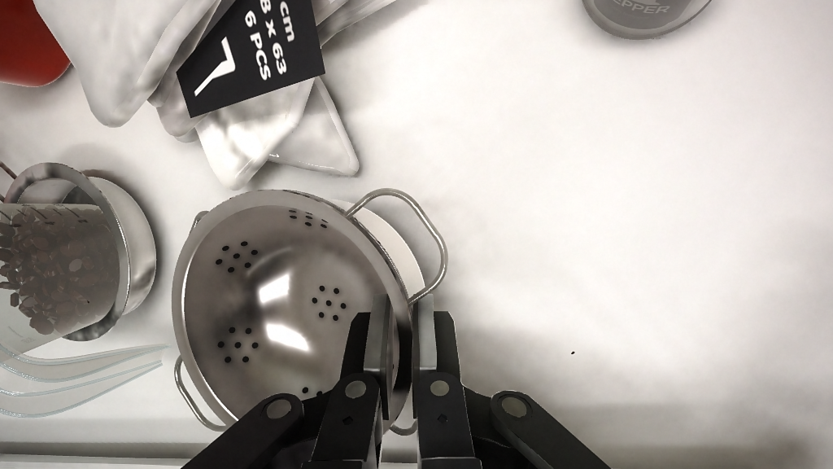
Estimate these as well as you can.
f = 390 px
The white folded napkins @ (266, 111) is how far from the camera? I need it in millimetres.

About 170 mm.

What is the separation between the fingertips and the steel dish @ (125, 230)? I need it in millimetres.

About 170 mm.

What's the left/right, up/down, in/out move that gets the jaws onto the spot at pixel (45, 445)? I need it in millimetres.

272 mm to the left, 183 mm down, 67 mm forward.

Give me the depth of the spot at pixel (490, 192). I need it in millimetres.

About 171 mm.

How far does the spot at pixel (268, 238) sit from the gripper fingertips? I need it in millimetres.

About 65 mm.

